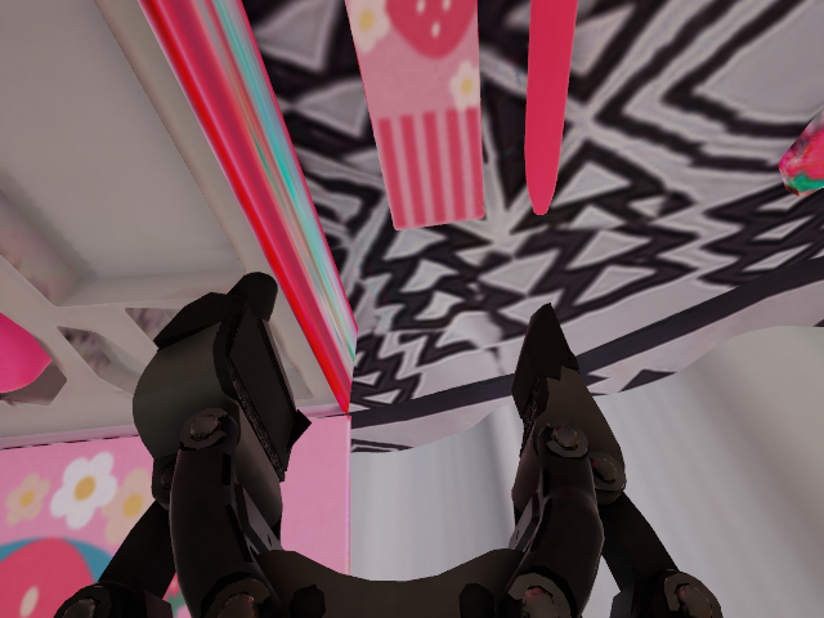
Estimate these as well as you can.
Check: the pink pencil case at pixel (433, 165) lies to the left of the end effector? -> no
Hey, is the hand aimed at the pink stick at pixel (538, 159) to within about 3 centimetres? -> no
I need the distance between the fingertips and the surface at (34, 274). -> roughly 14.4 centimetres
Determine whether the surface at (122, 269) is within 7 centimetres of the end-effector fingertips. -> no
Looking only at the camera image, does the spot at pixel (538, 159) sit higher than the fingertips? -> yes
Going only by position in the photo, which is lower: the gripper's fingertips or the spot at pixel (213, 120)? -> the gripper's fingertips
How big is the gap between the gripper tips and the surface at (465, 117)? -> roughly 7.9 centimetres
